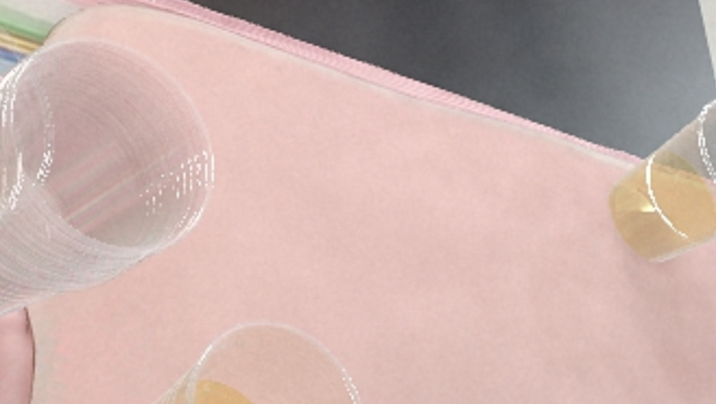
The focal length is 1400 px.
[request] Of the point at (573, 274) and the clear plastic cups at (138, 119), which one is farther from the camera? Reply in plain English.
[reply] Farther: the point at (573, 274)
[request] Of the point at (356, 5) and the point at (396, 385), which one is farther from the camera? Reply in plain English.
[reply] Farther: the point at (356, 5)
[request] Of the point at (570, 250) and the point at (112, 339), which one is farther from the camera? Reply in plain English.
[reply] Farther: the point at (570, 250)
[request] Of the point at (649, 289) and the point at (573, 108), which one is farther from the camera? Reply in plain English.
[reply] Farther: the point at (573, 108)
[request] How far apart are the point at (396, 385) and the clear plastic cups at (138, 119) in real space, point to point? Reply in plain English.
[reply] Around 18.8 centimetres.
